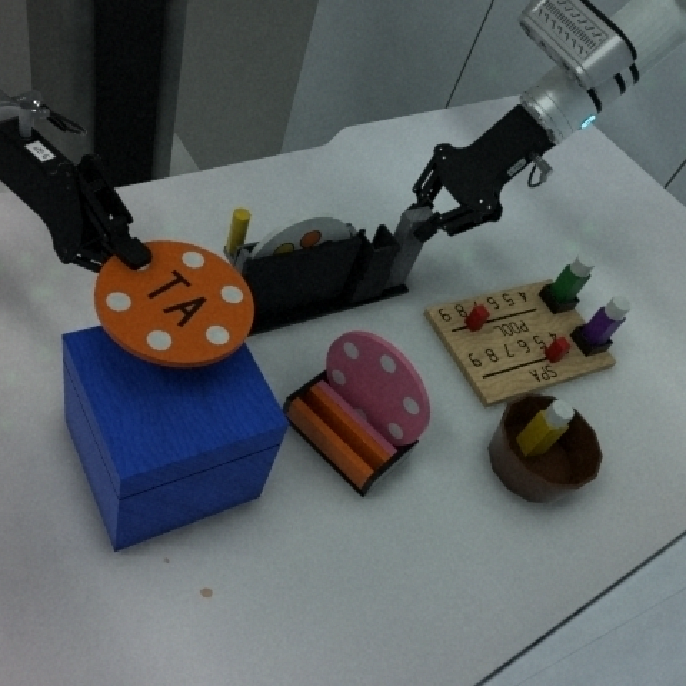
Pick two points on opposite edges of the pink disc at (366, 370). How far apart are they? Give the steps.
Actual size: about 10.2 cm
Opposite edges: (335, 339), (425, 429)
Size in the image = sqrt((425 - 335)^2 + (429 - 339)^2) = 127 px
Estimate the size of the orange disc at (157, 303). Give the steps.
Actual size: about 10.3 cm
Opposite edges: (94, 303), (252, 303)
Size in the image = 252 - 94 = 158 px
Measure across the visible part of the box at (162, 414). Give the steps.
Actual size: about 15.1 cm
Opposite edges: (75, 448), (264, 376)
Size in the image = sqrt((264 - 75)^2 + (448 - 376)^2) = 202 px
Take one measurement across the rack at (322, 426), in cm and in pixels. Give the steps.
Actual size: about 10.3 cm
Opposite edges: (304, 384), (392, 471)
Size in the image = sqrt((392 - 304)^2 + (471 - 384)^2) = 124 px
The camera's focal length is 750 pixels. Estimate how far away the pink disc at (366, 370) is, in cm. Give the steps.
Distance from the camera = focal length * actual size / size in the image = 750 * 10.2 / 127 = 60.2 cm
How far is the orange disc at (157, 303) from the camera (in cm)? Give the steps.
Distance from the camera = focal length * actual size / size in the image = 750 * 10.3 / 158 = 48.9 cm
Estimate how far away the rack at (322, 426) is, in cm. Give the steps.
Distance from the camera = focal length * actual size / size in the image = 750 * 10.3 / 124 = 62.3 cm
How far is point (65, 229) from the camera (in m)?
0.514
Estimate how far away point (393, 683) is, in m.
0.527
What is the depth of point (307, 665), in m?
0.519
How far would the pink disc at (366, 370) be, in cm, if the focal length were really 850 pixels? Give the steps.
Distance from the camera = focal length * actual size / size in the image = 850 * 10.2 / 127 = 68.3 cm
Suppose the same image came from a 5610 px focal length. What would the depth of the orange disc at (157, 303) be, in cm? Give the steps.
Distance from the camera = focal length * actual size / size in the image = 5610 * 10.3 / 158 = 365.7 cm
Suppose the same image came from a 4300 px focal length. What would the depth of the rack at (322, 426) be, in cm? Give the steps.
Distance from the camera = focal length * actual size / size in the image = 4300 * 10.3 / 124 = 357.2 cm
